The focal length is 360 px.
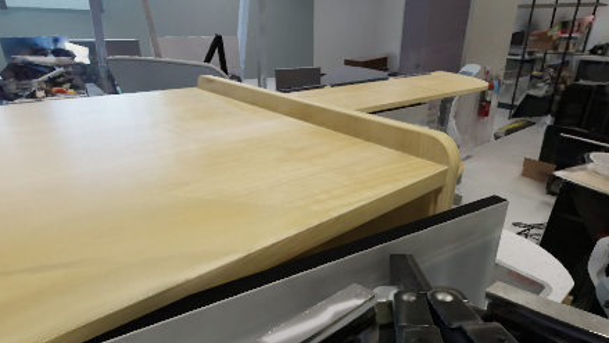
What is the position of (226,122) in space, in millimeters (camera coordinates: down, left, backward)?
(-44, 70, -327)

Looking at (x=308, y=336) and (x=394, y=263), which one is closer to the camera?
(x=308, y=336)

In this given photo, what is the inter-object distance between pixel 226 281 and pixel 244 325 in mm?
18

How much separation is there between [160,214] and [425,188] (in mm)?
148

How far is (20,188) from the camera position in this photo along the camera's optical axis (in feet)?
0.650

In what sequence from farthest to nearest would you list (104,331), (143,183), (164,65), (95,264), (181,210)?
(164,65), (143,183), (181,210), (95,264), (104,331)

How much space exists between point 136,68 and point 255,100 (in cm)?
71.2

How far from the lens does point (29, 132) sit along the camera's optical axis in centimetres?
29.7

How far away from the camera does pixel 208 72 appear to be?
0.891 metres

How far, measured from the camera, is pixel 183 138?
0.929 feet

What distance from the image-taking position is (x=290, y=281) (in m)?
0.138

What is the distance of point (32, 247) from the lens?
14.6 centimetres

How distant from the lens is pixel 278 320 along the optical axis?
0.141 meters

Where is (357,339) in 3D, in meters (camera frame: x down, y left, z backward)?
(0.051, -0.016, -0.107)

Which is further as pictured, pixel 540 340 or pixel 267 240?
pixel 267 240

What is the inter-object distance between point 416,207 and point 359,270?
0.113 metres

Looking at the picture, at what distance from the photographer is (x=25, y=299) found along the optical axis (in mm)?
119
